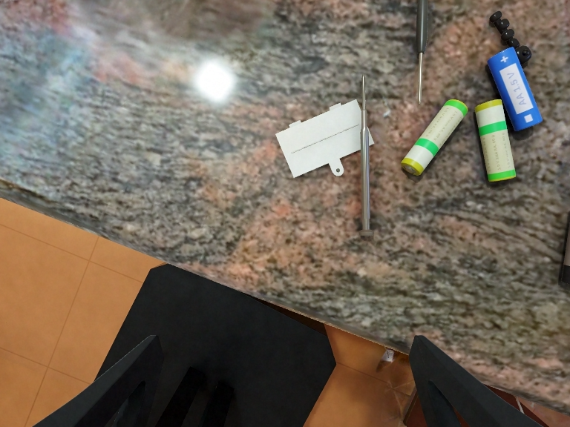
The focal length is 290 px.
Should the TCP slide left or right to align with the dark handled screwdriver at (x=422, y=27)?
a: left b: right
b: right
tool tip to the white battery cover at (x=342, y=136), distance please
a: 0.13 m b: 0.07 m
a: 0.13 m
What is the current distance between the fingertips and the blue battery at (x=508, y=63)?
a: 0.32 m b: 0.78 m c: 0.50 m d: 0.21 m
d: 0.21 m
Relative to the gripper, how far over to the left or right is the silver screwdriver at (x=365, y=140)?
a: 0.05 m right b: 0.05 m left
a: 0.05 m right
What does the arm have to do, in the gripper's frame, to bring its fingertips to pixel (x=111, y=67)?
a: 0.12 m left, then 0.10 m down, then 0.14 m forward b: 0.12 m right, then 0.10 m up, then 0.14 m forward c: 0.12 m right, then 0.10 m down, then 0.14 m forward d: 0.12 m left, then 0.10 m up, then 0.14 m forward
d: 0.12 m left, then 0.10 m up, then 0.14 m forward
